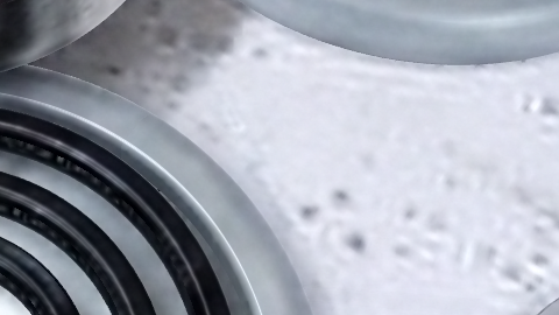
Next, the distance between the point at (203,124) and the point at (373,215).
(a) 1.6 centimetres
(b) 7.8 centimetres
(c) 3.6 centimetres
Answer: (c)
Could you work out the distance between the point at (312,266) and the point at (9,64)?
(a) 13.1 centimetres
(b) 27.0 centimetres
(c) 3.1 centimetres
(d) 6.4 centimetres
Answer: (d)
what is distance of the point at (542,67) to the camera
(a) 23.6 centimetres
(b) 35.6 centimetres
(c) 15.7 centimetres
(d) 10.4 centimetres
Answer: (a)
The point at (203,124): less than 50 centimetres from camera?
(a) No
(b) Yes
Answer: (b)
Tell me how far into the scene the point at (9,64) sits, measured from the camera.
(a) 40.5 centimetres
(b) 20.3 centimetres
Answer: (b)
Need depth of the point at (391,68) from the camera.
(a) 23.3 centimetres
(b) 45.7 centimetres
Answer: (a)
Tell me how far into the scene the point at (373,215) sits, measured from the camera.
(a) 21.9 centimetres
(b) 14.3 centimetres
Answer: (a)
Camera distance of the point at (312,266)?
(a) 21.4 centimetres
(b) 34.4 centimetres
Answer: (a)
